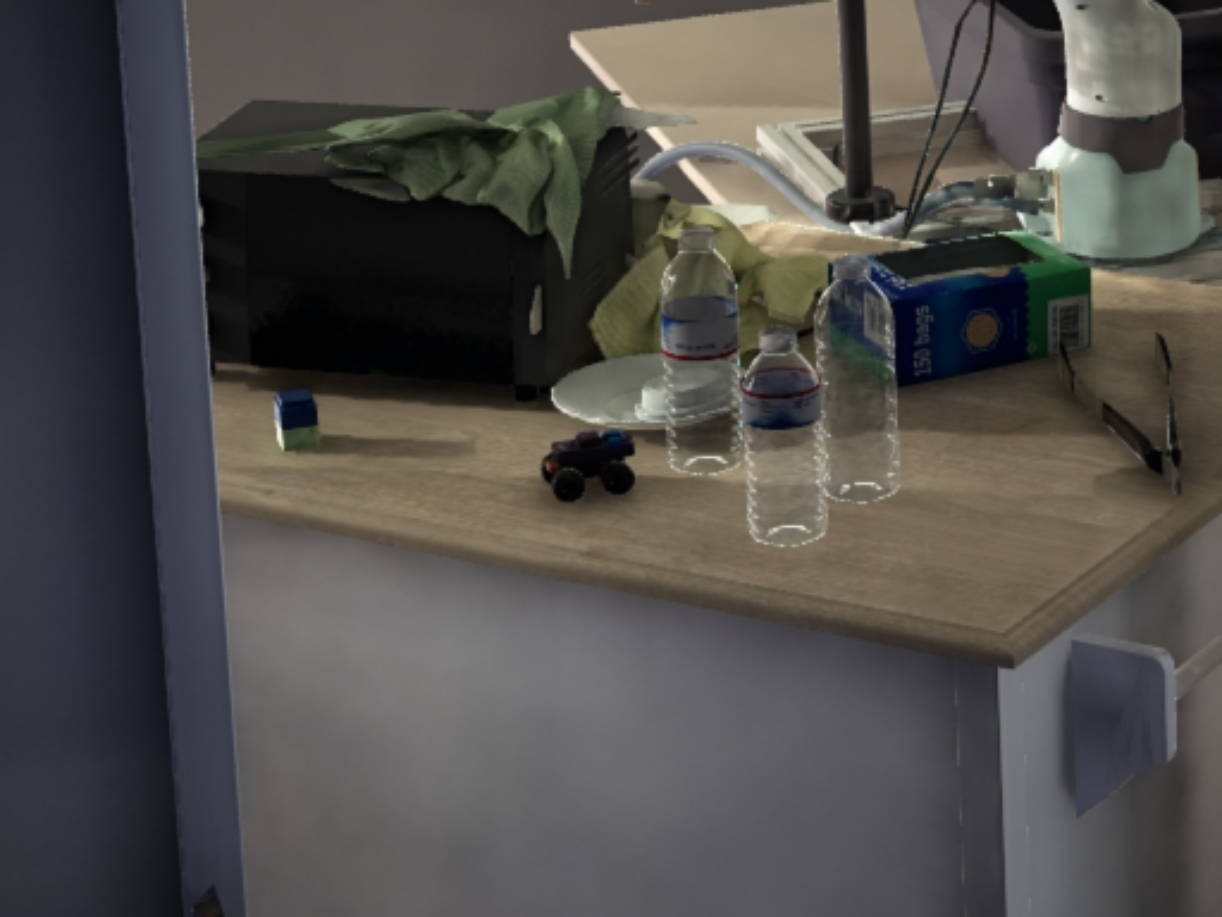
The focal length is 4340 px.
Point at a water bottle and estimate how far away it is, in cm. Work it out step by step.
Location: (791, 517)
Opposite edges: (778, 351), (790, 546)
Size in pixels = √((790 - 778)² + (546 - 351)²) = 195 px
Physical size ≈ 15.6 cm
Distance = focal length × physical size / size in pixels = 4340 × 15.6 / 195 = 347.2 cm
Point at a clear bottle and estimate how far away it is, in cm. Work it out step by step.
Location: (867, 325)
Opposite edges: (850, 279), (865, 503)
Size in pixels = √((865 - 850)² + (503 - 279)²) = 225 px
Physical size ≈ 18.3 cm
Distance = focal length × physical size / size in pixels = 4340 × 18.3 / 225 = 353.0 cm
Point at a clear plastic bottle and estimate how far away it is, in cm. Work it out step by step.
Location: (710, 388)
Opposite edges: (697, 251), (705, 475)
Size in pixels = √((705 - 697)² + (475 - 251)²) = 224 px
Physical size ≈ 18.7 cm
Distance = focal length × physical size / size in pixels = 4340 × 18.7 / 224 = 362.3 cm
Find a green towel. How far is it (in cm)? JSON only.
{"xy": [559, 149], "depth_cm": 369.8}
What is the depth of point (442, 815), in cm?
363.5
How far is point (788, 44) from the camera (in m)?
5.16
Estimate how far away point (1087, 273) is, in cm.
375.5
